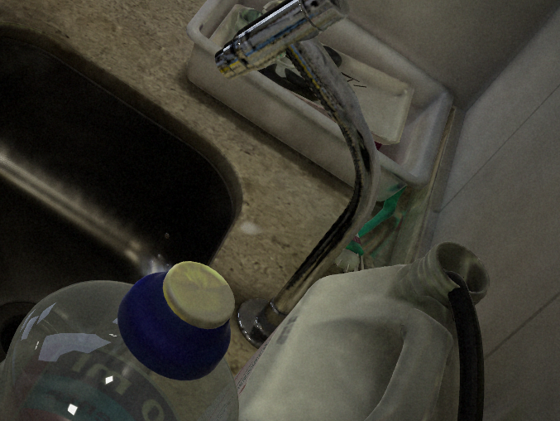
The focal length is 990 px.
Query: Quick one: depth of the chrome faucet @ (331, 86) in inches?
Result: The depth is 28.3 inches.
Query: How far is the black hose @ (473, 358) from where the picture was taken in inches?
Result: Maybe 20.8 inches.
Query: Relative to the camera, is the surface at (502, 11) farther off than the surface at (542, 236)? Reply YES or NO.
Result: YES
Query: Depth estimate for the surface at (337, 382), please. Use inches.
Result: It's about 21.5 inches away.
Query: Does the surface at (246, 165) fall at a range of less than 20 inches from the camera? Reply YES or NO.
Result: NO
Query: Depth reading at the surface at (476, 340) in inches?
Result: The depth is 21.1 inches.
